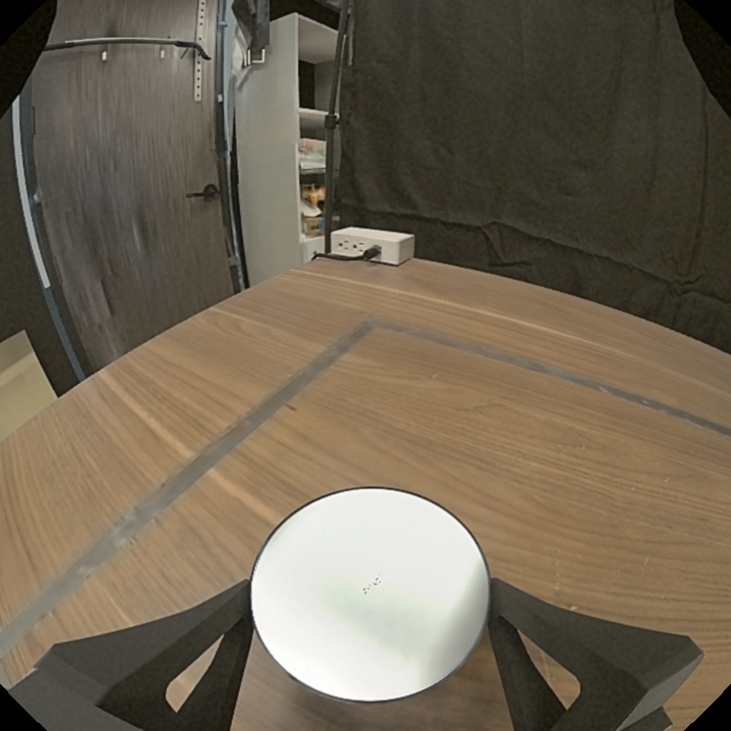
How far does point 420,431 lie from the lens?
9.32 inches

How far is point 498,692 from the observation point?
9.0cm

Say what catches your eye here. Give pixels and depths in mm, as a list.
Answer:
- white box (383, 242): 537 mm
- round white lid (337, 570): 97 mm

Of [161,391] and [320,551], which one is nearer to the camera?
[320,551]

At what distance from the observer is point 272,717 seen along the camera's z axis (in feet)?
0.271

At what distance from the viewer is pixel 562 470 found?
0.199 meters

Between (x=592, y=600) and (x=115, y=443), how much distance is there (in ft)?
1.132

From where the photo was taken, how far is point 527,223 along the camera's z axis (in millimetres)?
546

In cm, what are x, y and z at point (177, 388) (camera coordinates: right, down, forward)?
(-17.3, 2.2, 27.4)

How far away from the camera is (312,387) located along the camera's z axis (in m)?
0.278

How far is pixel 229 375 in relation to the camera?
292mm

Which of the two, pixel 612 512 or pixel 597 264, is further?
pixel 597 264

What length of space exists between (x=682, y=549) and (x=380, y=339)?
1.085ft

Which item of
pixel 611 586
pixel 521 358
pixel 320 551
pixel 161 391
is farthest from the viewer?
pixel 521 358

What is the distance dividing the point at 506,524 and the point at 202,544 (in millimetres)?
177

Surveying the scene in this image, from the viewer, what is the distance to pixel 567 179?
0.476 metres

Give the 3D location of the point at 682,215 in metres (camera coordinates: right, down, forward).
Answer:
(0.577, -0.273, 0.366)

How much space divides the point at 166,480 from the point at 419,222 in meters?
0.643
